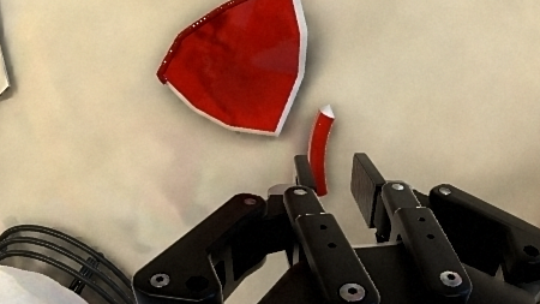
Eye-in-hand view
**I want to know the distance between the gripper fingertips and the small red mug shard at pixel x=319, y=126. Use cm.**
2.9 cm.

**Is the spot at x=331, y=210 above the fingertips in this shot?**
No.

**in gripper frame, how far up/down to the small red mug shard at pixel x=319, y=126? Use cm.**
1.7 cm up.

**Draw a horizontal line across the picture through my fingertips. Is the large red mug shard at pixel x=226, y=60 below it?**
No.

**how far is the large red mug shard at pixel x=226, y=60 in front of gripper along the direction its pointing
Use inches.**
1.3 in.

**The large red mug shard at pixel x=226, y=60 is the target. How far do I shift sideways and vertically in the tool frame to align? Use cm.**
5.4 cm to the left, 5.2 cm up.

